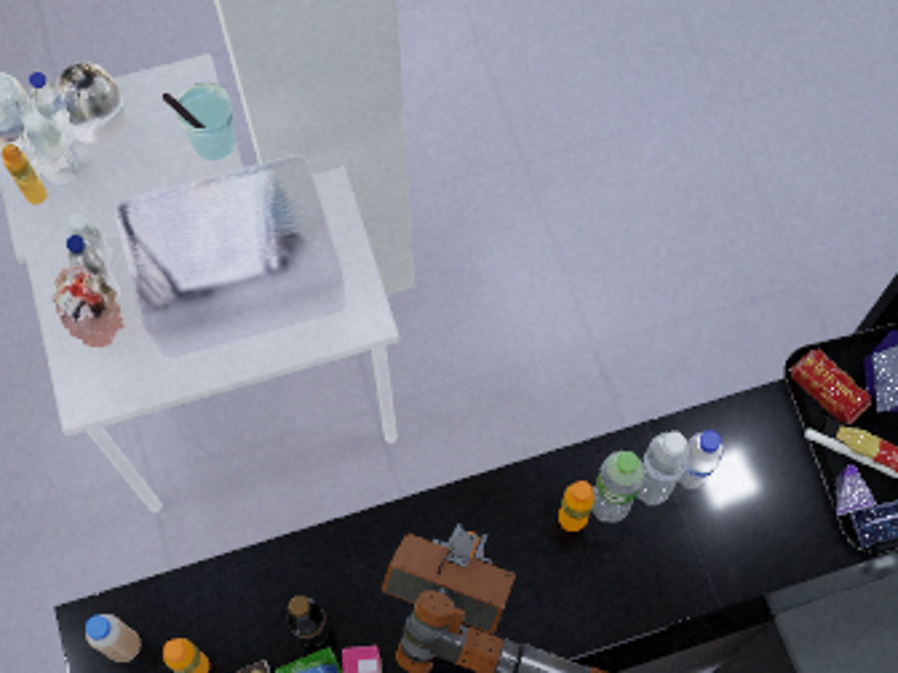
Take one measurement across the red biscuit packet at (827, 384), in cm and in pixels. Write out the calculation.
True span: about 12.3 cm
Opposite edges: (801, 360), (860, 414)
Span in the image = sqrt((860 - 801)^2 + (414 - 360)^2) = 80 px
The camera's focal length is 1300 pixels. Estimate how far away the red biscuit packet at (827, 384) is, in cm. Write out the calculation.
Depth = focal length * true span / span in the image = 1300 * 12.3 / 80 = 199.9 cm
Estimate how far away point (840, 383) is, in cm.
204.6
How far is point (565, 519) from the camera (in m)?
1.975
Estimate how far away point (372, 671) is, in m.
1.825
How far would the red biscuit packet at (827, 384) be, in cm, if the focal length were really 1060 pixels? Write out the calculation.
Depth = focal length * true span / span in the image = 1060 * 12.3 / 80 = 163.0 cm
